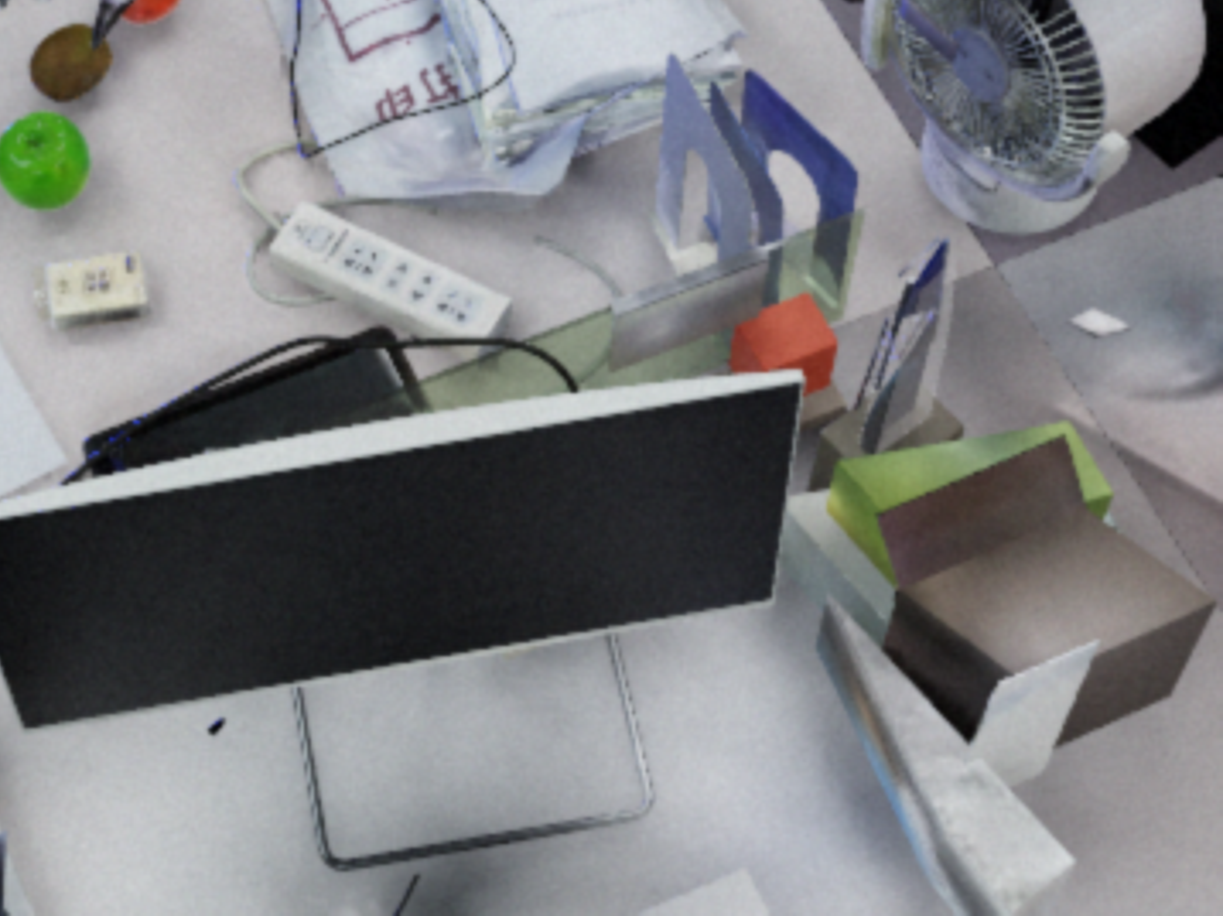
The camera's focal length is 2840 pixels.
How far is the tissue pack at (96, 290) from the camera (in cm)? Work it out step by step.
Real size ≈ 9.2 cm
Endpoints: (34, 299), (146, 283)
Size in the image = sqrt((146 - 34)^2 + (299 - 283)^2) = 113 px
Distance from the camera = focal length * real size / size in the image = 2840 * 9.2 / 113 = 231.2 cm
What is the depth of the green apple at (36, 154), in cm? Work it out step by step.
Real size ≈ 8.1 cm
Endpoints: (8, 126), (78, 196)
Size in the image = sqrt((78 - 8)^2 + (196 - 126)^2) = 99 px
Distance from the camera = focal length * real size / size in the image = 2840 * 8.1 / 99 = 232.4 cm
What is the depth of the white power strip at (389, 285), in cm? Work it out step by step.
Real size ≈ 6.0 cm
Endpoints: (375, 317), (406, 250)
Size in the image = sqrt((406 - 375)^2 + (317 - 250)^2) = 74 px
Distance from the camera = focal length * real size / size in the image = 2840 * 6.0 / 74 = 230.3 cm
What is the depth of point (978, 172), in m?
2.27
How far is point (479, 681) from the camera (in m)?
2.13
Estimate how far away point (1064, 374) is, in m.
2.25
